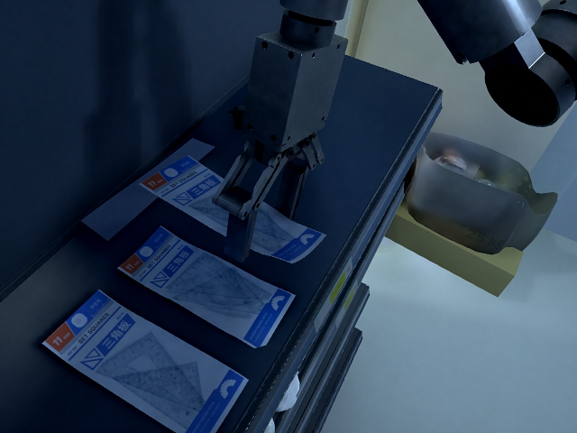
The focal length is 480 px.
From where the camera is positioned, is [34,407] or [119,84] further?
[119,84]

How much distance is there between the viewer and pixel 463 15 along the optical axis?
358 mm

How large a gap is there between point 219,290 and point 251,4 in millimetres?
471

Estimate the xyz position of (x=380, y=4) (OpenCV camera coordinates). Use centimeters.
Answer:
(33.8, -78.1, 176.5)

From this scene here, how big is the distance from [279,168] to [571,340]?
5.948ft

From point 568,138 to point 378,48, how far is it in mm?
826

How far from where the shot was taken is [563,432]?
1544mm

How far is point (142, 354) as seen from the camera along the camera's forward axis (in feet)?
1.558

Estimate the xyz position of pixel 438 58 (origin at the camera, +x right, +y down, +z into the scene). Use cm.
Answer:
(56.5, -59.5, 179.8)

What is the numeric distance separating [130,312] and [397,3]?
161.0cm

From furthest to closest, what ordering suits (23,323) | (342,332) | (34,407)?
(342,332)
(23,323)
(34,407)

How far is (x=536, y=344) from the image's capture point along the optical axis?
1757mm

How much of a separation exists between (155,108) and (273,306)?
1.017 ft

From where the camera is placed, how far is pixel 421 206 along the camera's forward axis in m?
1.852

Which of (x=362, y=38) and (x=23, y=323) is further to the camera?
(x=362, y=38)

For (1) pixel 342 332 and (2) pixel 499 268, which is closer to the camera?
(1) pixel 342 332

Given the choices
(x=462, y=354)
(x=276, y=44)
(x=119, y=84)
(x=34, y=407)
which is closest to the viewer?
(x=276, y=44)

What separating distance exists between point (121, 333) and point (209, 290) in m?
0.102

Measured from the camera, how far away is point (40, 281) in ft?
1.715

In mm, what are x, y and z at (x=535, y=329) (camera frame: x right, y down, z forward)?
(928, 426, 1799)

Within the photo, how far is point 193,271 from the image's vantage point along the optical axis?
0.547 m

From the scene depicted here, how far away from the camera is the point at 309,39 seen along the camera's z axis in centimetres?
35.6

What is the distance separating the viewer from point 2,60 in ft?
1.322
